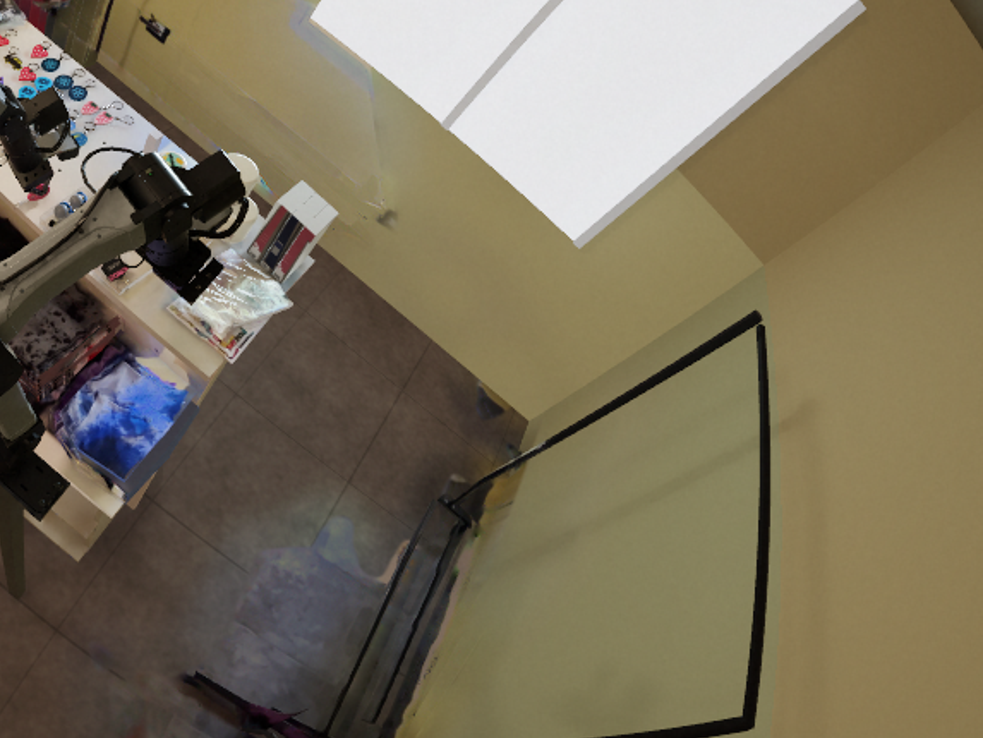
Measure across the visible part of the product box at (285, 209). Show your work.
Real span ~ 19.3 cm
Endpoints: (250, 255), (306, 183)
Apparent span = sqrt((306 - 250)**2 + (255 - 183)**2) = 91 px
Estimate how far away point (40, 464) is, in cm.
85.5
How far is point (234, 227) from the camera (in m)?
0.719
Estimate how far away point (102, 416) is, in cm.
127.1
